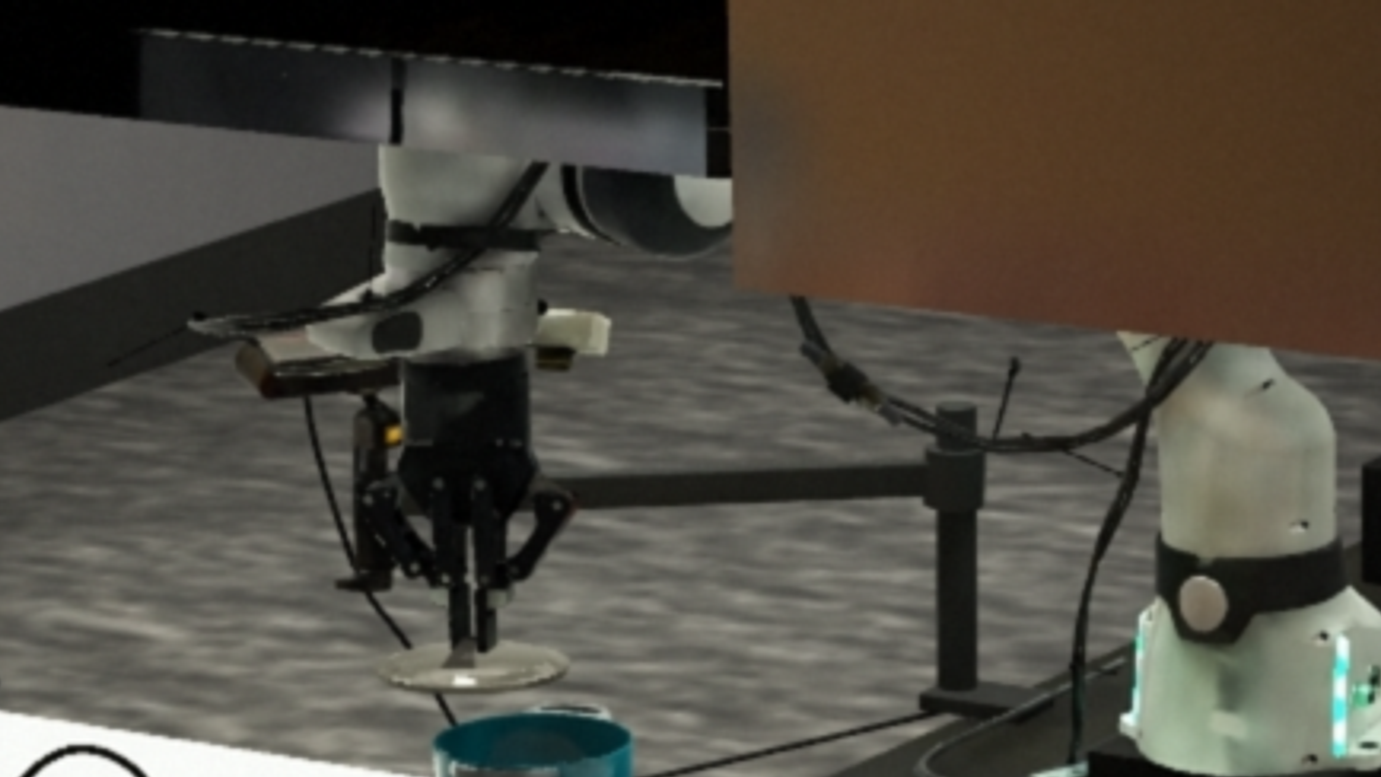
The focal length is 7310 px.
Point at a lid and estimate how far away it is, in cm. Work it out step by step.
Pixel: (437, 660)
Edges: (379, 665), (569, 665)
Size in pixels = 569 - 379 = 190 px
Real size ≈ 11.0 cm
Depth = focal length * real size / size in pixels = 7310 * 11.0 / 190 = 423.2 cm
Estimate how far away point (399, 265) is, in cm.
415.3
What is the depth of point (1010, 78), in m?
3.33
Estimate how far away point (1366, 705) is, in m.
4.67
